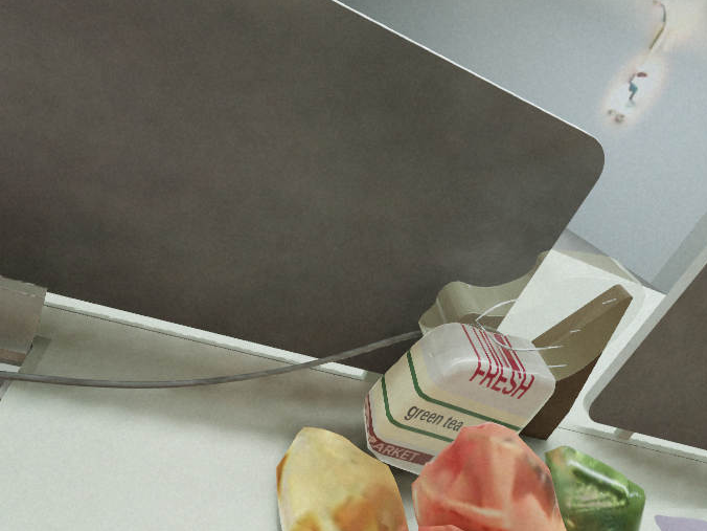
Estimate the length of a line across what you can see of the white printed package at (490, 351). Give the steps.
Real size ≈ 13.9 cm
Edges: (437, 296), (542, 406)
Size in the image = √((542 − 437)² + (406 − 296)²) = 152 px
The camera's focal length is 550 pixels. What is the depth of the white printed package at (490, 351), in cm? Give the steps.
Depth = focal length × real size / size in the image = 550 × 13.9 / 152 = 50.3 cm
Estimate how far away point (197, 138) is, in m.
0.433
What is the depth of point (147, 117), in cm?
41.7
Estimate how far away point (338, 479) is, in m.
0.433
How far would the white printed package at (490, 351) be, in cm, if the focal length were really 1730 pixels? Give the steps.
Depth = focal length × real size / size in the image = 1730 × 13.9 / 152 = 158.2 cm
